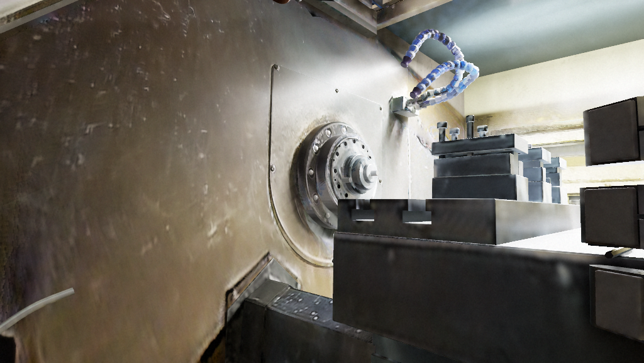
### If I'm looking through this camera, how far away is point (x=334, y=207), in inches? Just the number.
23.6

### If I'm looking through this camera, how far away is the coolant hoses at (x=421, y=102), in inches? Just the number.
31.0

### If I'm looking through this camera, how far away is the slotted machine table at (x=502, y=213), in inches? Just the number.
9.2

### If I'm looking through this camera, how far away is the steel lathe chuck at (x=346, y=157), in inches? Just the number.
24.1

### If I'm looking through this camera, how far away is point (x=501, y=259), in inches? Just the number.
8.5

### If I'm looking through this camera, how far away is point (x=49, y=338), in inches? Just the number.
13.8

